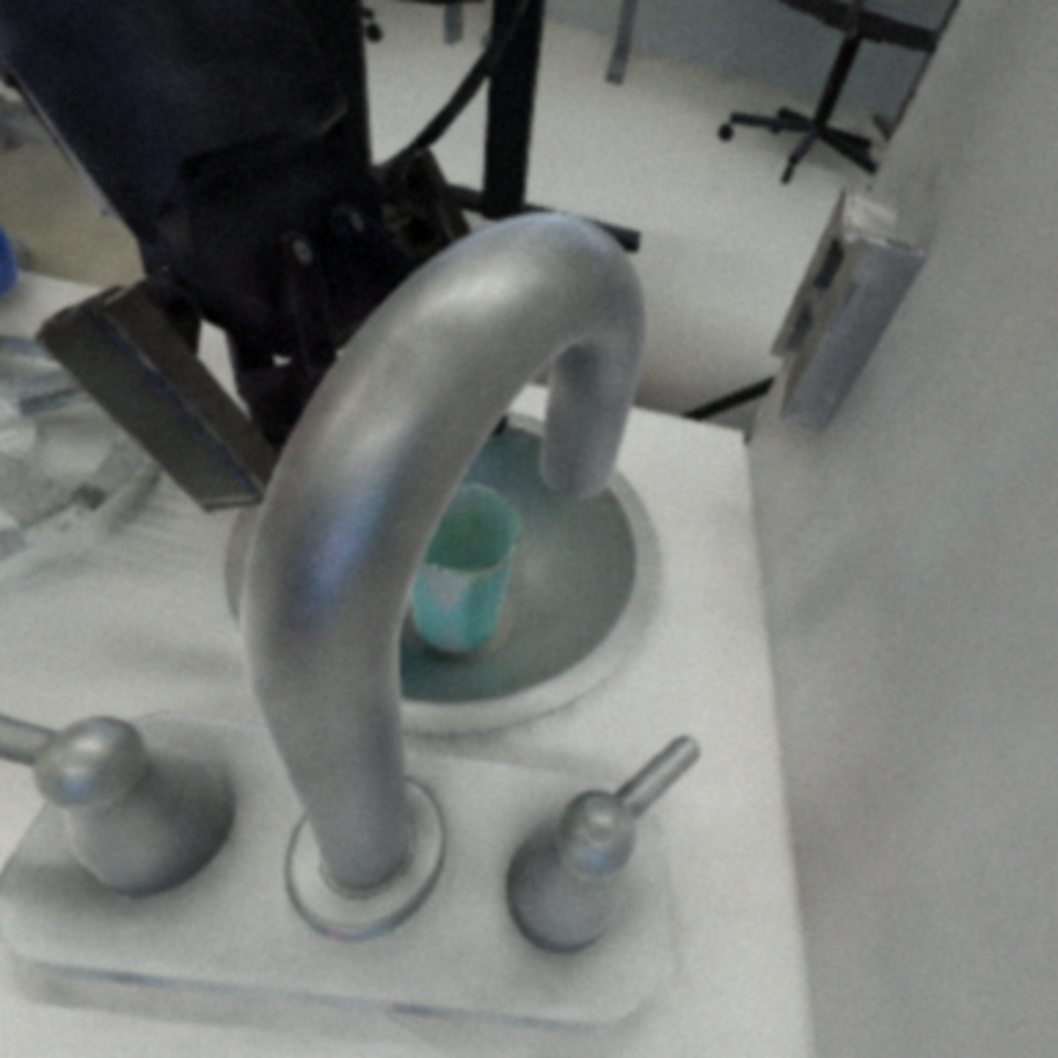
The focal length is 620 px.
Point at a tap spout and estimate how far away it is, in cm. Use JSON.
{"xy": [530, 282], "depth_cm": 7.6}
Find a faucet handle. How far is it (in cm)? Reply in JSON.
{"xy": [108, 781], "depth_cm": 11.8}
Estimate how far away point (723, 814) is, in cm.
20.0
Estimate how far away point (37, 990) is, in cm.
14.1
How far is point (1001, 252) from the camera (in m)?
0.153
